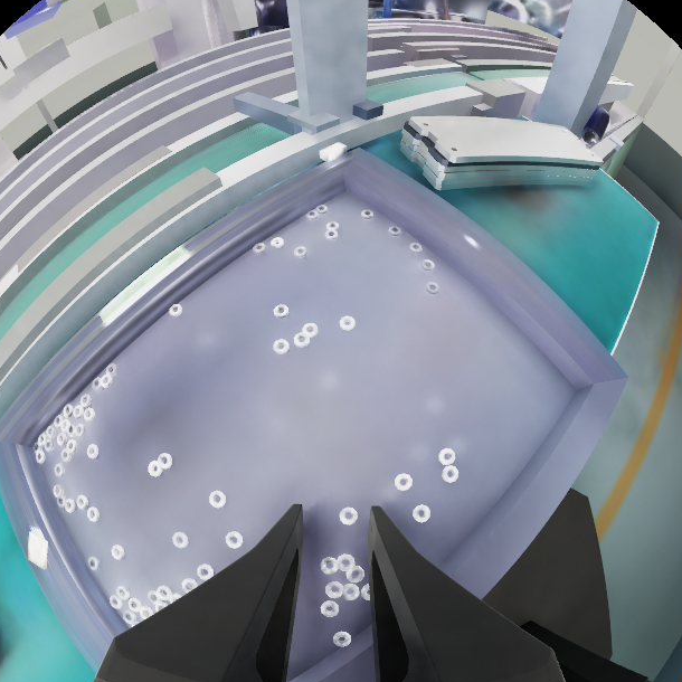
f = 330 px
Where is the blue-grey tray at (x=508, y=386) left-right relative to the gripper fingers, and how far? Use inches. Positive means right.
2.8
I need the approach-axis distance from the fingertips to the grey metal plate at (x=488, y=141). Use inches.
4.8
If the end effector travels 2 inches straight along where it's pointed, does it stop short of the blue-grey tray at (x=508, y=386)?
No
